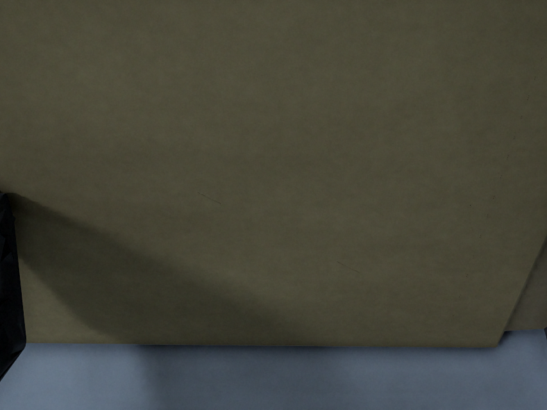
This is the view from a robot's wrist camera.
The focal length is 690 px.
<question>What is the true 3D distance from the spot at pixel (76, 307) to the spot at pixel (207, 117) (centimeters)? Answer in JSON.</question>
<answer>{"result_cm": 4.7}</answer>
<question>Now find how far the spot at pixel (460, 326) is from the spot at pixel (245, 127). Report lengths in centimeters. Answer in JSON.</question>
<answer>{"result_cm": 5.5}</answer>
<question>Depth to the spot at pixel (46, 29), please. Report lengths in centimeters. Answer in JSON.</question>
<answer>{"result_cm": 7.2}</answer>
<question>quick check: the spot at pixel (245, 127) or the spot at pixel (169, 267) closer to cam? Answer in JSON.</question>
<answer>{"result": "spot at pixel (245, 127)"}</answer>
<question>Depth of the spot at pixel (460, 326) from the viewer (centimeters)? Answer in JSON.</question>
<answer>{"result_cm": 11.3}</answer>
